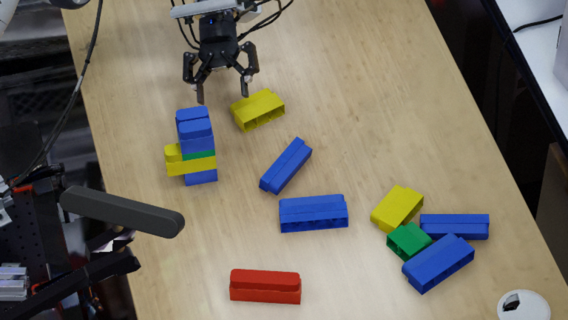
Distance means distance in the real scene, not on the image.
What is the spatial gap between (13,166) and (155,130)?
0.287 meters

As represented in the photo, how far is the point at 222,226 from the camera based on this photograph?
2560mm

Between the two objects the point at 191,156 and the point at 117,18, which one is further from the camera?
the point at 117,18

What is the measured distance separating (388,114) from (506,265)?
42.2 centimetres

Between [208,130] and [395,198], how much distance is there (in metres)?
0.372

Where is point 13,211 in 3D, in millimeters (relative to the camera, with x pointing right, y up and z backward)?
(-505, -96, -2550)

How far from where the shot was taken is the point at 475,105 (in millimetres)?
2740

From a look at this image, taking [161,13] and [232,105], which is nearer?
[232,105]

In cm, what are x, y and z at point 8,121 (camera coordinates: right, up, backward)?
(-68.0, 9.4, -336.8)

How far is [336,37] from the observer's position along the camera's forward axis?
113.12 inches

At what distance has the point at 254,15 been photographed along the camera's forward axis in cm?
268.9

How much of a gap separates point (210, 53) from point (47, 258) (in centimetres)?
50.1

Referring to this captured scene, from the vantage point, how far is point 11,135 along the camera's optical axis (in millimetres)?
2693

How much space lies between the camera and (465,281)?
2.465m

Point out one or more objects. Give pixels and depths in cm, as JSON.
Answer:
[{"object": "blue long building block", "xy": [470, 224], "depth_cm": 251.1}, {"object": "green building block", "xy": [410, 243], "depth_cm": 248.4}, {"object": "red building block", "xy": [288, 290], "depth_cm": 241.1}, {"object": "grommet cap", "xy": [526, 310], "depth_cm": 241.9}, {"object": "yellow building block", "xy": [242, 110], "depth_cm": 270.3}]

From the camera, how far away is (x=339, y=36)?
9.431 feet

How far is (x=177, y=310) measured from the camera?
244.0 cm
